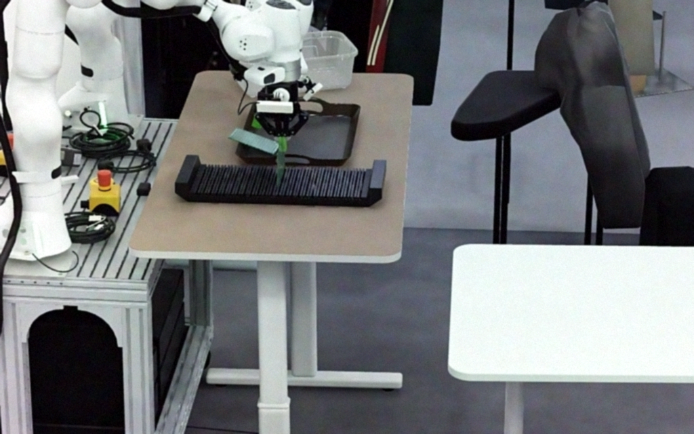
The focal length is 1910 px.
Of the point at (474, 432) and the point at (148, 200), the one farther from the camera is the point at (474, 432).
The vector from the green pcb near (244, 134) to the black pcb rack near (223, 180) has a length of 0.29 meters.
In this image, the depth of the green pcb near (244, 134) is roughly 4.75 meters.
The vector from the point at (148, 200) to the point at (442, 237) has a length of 2.14 meters.
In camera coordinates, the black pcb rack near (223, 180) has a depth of 4.49 meters.
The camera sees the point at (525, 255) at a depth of 4.17 meters.
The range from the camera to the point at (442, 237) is 6.44 meters.
